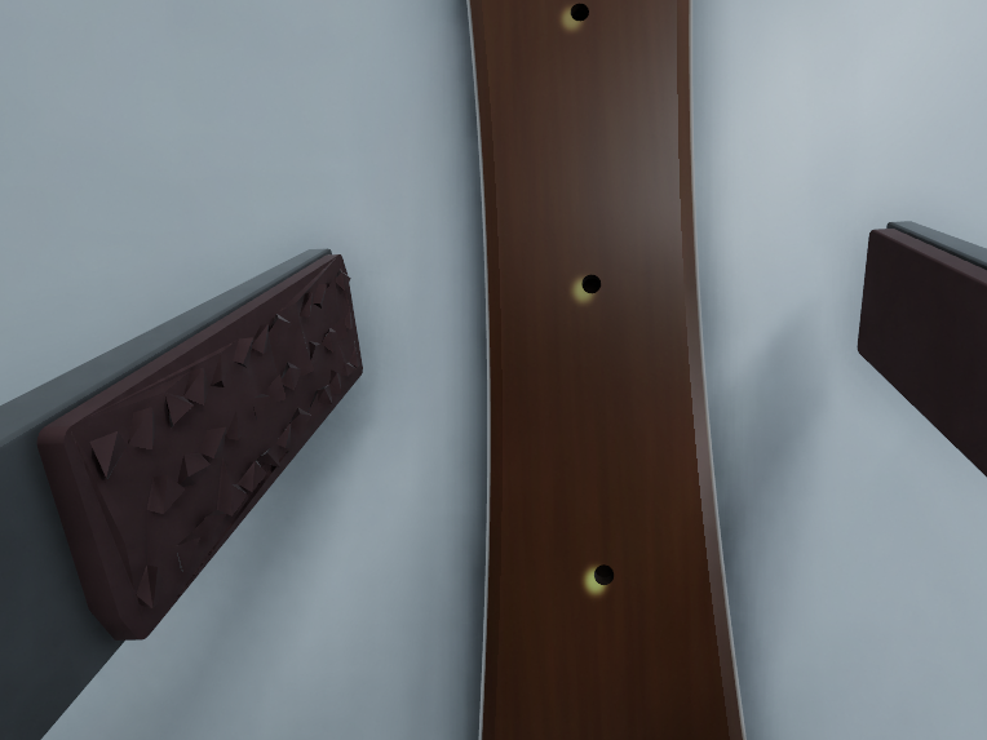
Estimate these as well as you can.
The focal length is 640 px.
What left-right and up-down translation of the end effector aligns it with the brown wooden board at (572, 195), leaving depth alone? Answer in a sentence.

Move 0.6 cm to the left and 1.4 cm up to align with the brown wooden board.

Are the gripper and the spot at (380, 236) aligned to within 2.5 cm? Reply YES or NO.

NO

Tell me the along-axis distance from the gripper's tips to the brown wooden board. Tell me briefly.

1.5 cm along the approach axis.

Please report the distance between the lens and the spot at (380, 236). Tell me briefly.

Maybe 12.3 cm.

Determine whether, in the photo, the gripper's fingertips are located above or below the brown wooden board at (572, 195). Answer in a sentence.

The gripper's fingertips appear below the brown wooden board at (572, 195) in the photo.

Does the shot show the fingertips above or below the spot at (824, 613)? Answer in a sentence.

The fingertips appear above the spot at (824, 613) in the shot.

